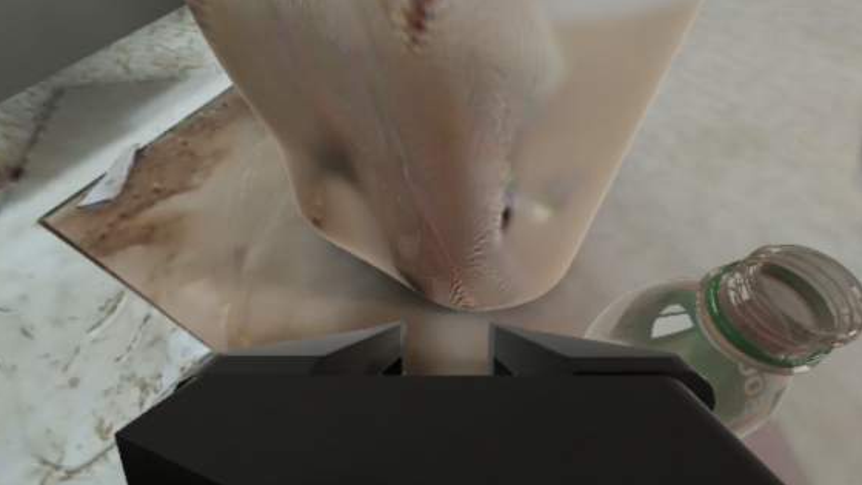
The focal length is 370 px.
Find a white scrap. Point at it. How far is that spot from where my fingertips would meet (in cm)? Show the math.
Where the fingertips would meet: at (447, 339), depth ≈ 12.9 cm
White scrap: at (110, 191), depth ≈ 38.5 cm
Forward = object depth - fingertip depth = 38.5 - 12.9 = 25.6 cm
Right of the fingertips ≈ -35.6 cm
Down from the fingertips ≈ -9.5 cm
Distance = sqrt(forward^2 + right^2 + down^2) = sqrt(25.6^2 + (-35.6)^2 + (-9.5)^2) = 44.9 cm
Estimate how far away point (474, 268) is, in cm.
23.7
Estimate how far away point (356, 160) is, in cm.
20.2
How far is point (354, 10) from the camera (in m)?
0.12
